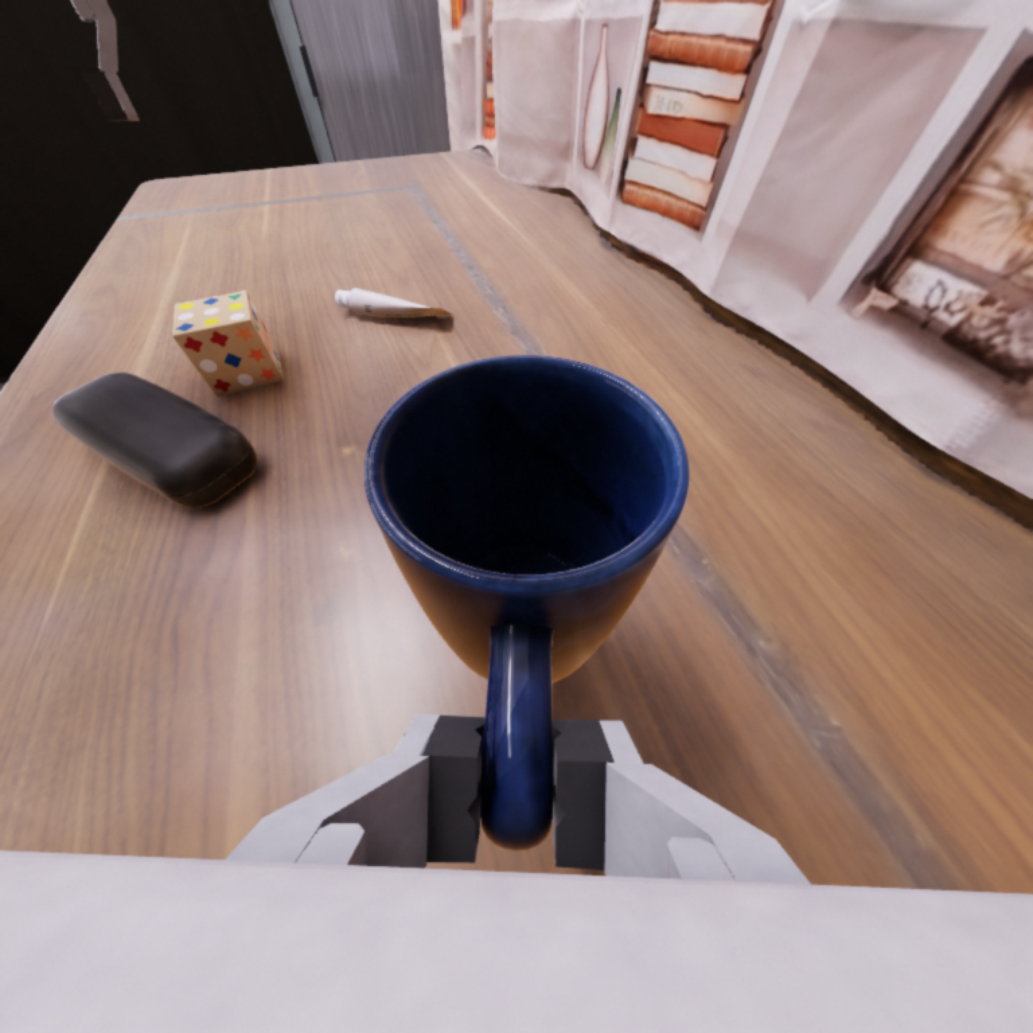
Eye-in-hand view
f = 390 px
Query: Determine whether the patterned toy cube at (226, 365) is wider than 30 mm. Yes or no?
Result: Yes
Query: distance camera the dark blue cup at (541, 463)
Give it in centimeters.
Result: ~15.5 cm
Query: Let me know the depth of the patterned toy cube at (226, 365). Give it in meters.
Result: ~0.331 m
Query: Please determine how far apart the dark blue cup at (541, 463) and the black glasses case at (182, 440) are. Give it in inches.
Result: ~9.9 in
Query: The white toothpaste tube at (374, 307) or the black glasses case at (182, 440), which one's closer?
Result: The black glasses case
